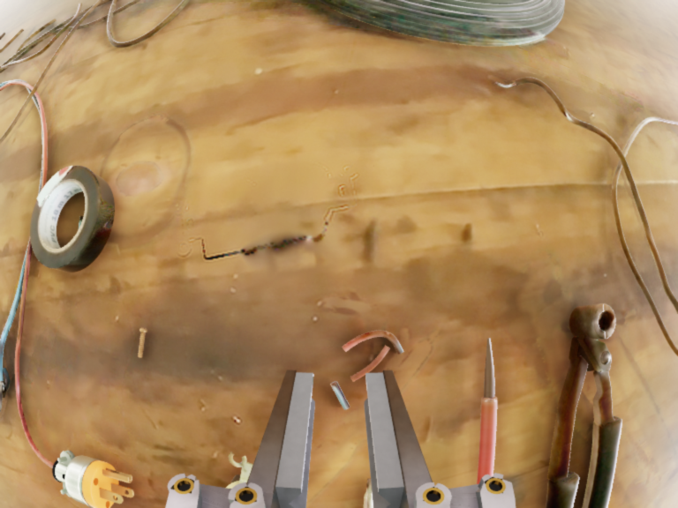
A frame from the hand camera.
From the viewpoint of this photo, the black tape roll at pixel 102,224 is 7 in away.
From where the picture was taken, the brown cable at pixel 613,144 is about 7 in away.
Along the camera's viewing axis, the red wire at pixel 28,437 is 6 in out.
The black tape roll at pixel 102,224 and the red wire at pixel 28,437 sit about 7 in from each other.
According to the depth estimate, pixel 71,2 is 9 in from the camera.
